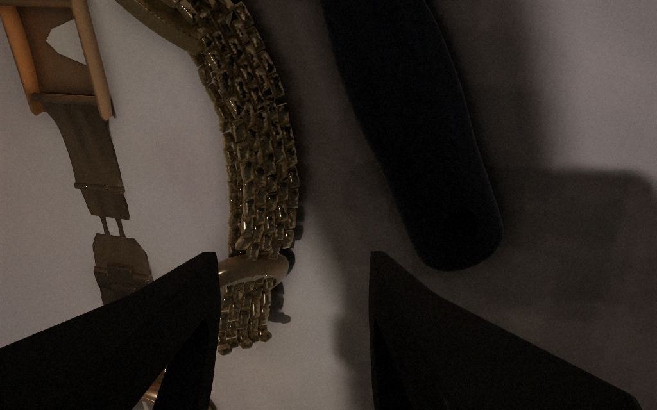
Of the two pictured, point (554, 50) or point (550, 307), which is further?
point (550, 307)

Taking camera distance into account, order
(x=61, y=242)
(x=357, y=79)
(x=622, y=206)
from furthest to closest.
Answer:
(x=61, y=242), (x=622, y=206), (x=357, y=79)

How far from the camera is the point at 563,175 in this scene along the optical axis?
0.172 m

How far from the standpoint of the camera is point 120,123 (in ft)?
0.686

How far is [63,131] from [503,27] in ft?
0.452

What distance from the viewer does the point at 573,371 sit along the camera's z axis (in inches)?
2.90

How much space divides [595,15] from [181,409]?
118 millimetres

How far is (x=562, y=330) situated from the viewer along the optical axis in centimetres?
19.8

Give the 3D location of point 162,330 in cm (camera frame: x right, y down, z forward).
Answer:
(-2.4, 1.8, 9.8)

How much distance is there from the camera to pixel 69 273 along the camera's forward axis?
255mm

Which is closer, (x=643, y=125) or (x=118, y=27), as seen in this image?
(x=643, y=125)

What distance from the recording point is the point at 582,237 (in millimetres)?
180

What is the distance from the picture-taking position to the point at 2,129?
0.226 metres

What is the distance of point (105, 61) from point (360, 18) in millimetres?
90

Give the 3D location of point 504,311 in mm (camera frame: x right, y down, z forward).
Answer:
(51, 31, 201)

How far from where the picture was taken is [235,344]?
0.696 ft

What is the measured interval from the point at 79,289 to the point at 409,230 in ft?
0.481
